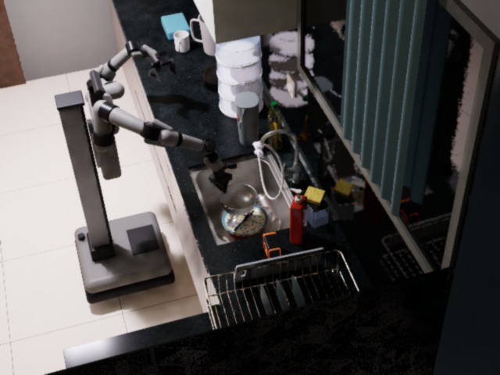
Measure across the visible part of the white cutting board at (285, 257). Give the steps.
Real span ≈ 36.5 cm
Edges: (235, 268), (324, 249)
Apparent span = √((324 − 235)² + (268 − 249)²) = 91 px
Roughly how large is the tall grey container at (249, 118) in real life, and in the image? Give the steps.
Real span ≈ 27.5 cm
Edges: (247, 91), (247, 146)
Apparent span = 146 − 91 = 55 px
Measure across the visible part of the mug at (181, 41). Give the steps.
Real span ≈ 12.9 cm
Edges: (180, 30), (182, 52)
Apparent span = √((182 − 180)² + (52 − 30)²) = 22 px
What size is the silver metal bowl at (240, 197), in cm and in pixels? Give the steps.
Real span ≈ 17.8 cm
Edges: (219, 199), (257, 199)
Apparent span = 257 − 219 = 38 px
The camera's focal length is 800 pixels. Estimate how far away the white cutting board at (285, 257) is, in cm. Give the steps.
Distance = focal length × real span ÷ apparent span = 800 × 36.5 ÷ 91 = 320.9 cm
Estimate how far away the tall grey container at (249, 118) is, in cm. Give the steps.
Distance = focal length × real span ÷ apparent span = 800 × 27.5 ÷ 55 = 400.0 cm
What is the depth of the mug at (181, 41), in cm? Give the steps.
Distance = focal length × real span ÷ apparent span = 800 × 12.9 ÷ 22 = 469.1 cm
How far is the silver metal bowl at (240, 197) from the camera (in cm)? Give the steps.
Distance = focal length × real span ÷ apparent span = 800 × 17.8 ÷ 38 = 374.7 cm
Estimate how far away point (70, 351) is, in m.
3.11
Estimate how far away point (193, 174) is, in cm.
388.9
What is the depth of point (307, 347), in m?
2.49
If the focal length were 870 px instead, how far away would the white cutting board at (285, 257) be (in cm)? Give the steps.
Distance = focal length × real span ÷ apparent span = 870 × 36.5 ÷ 91 = 349.0 cm
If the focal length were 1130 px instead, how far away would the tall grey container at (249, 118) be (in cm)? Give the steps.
Distance = focal length × real span ÷ apparent span = 1130 × 27.5 ÷ 55 = 565.0 cm
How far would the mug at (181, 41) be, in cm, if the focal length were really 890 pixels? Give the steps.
Distance = focal length × real span ÷ apparent span = 890 × 12.9 ÷ 22 = 521.9 cm
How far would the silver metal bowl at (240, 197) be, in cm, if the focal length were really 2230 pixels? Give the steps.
Distance = focal length × real span ÷ apparent span = 2230 × 17.8 ÷ 38 = 1044.6 cm
